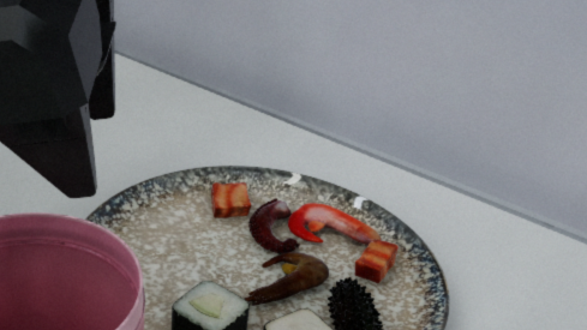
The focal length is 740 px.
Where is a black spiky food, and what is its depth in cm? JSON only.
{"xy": [352, 321], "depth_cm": 49.1}
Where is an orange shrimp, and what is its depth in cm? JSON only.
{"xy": [348, 226], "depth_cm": 59.4}
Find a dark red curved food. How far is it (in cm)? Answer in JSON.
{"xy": [276, 211], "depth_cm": 60.4}
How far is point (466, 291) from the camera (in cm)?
57.3
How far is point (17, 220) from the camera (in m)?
0.361
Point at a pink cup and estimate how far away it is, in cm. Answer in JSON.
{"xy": [41, 309], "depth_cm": 39.4}
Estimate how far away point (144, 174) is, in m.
0.690
